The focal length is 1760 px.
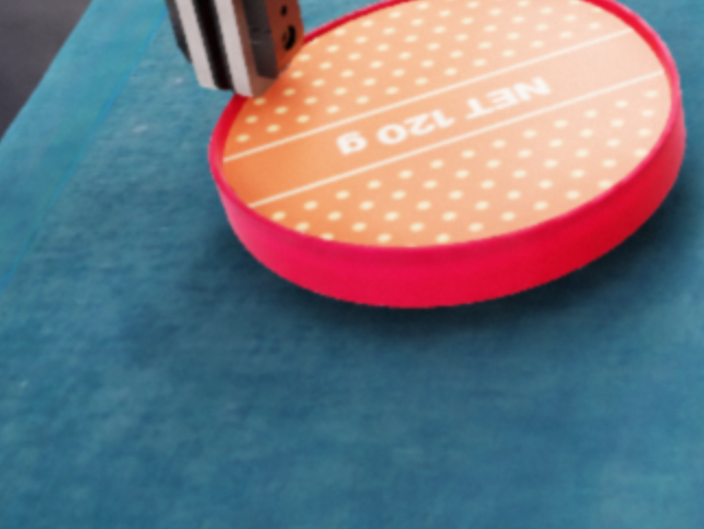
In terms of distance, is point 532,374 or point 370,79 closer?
point 532,374

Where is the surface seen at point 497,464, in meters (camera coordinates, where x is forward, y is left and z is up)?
(0.372, -0.031, -0.042)

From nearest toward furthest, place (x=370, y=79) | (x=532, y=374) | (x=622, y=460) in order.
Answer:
(x=622, y=460) → (x=532, y=374) → (x=370, y=79)

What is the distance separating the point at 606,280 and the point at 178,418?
105 millimetres

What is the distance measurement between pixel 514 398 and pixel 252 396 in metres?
0.061

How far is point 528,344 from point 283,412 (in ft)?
0.189

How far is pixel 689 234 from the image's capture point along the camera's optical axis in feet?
1.372

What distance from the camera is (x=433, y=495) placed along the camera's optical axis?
0.369m

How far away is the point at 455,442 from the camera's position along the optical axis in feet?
1.245

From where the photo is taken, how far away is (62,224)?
474 mm

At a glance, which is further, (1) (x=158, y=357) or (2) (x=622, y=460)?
(1) (x=158, y=357)

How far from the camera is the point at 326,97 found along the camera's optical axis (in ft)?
1.488

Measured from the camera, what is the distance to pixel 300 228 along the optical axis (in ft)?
1.353

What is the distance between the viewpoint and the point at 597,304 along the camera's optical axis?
0.405 metres

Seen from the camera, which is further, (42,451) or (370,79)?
(370,79)

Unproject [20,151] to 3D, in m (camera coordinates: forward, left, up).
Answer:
(0.506, 0.094, 0.032)

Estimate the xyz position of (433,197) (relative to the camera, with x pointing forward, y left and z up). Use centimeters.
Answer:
(41.2, -1.9, 1.6)

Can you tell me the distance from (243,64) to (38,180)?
8.1 cm

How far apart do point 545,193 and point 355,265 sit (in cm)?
4.8

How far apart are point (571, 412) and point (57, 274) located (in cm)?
14.8

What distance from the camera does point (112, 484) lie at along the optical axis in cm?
39.1

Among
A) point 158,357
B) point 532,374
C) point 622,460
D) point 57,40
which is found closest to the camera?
point 622,460

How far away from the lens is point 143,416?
16.01 inches
